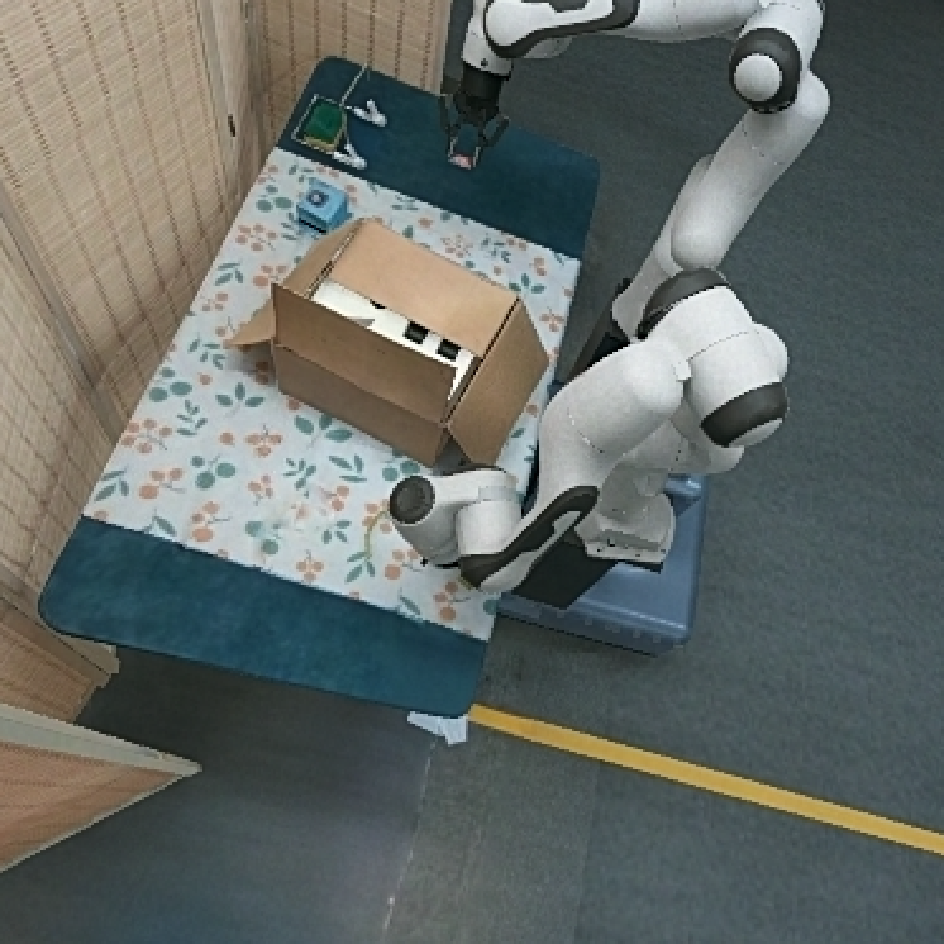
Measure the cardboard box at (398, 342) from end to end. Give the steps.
Real size ≈ 50.3 cm
Edges: (282, 283), (524, 407)
Size in pixels = sqrt((524 - 282)^2 + (407 - 283)^2) = 272 px
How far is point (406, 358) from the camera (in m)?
1.18
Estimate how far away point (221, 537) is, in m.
1.31
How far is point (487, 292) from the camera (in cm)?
143.8
